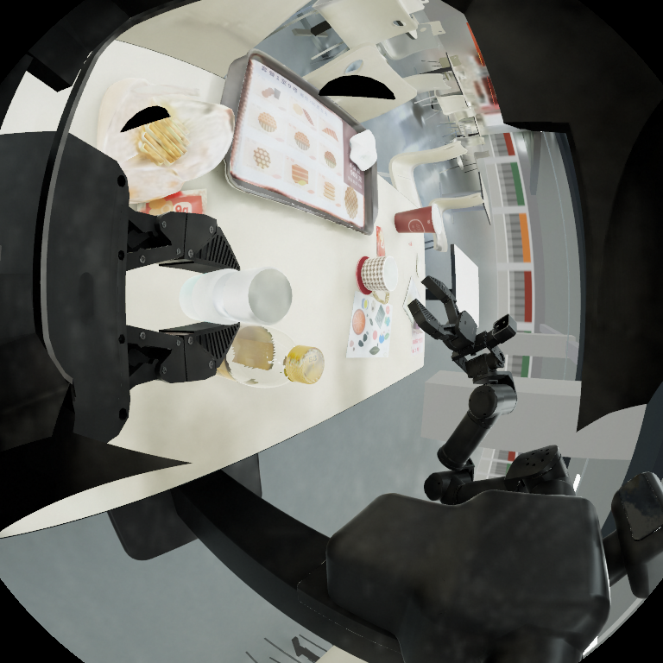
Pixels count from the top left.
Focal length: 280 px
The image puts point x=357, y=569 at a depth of 0.257 meters.
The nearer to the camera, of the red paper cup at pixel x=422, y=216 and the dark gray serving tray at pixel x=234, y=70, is the dark gray serving tray.
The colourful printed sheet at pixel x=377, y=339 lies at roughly 0.713 meters from the camera.
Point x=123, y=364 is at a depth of 0.068 meters.
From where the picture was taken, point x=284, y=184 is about 0.416 meters away.
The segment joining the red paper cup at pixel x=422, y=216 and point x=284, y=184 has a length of 0.442 meters.
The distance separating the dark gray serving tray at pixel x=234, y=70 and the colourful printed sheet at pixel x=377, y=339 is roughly 0.651 meters.
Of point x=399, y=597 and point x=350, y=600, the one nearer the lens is point x=399, y=597.
